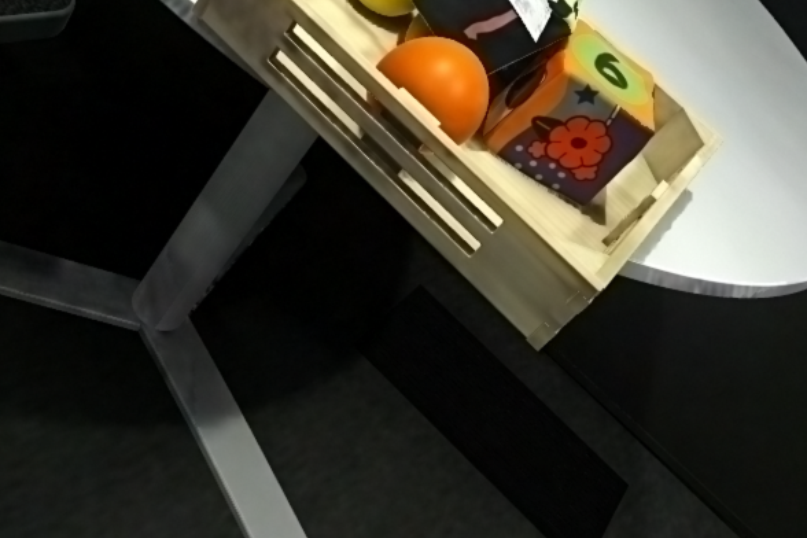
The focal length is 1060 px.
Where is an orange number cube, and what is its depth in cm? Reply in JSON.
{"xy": [557, 99], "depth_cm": 65.3}
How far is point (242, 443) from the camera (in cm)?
137.1
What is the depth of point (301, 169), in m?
1.855
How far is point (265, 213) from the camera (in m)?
1.719
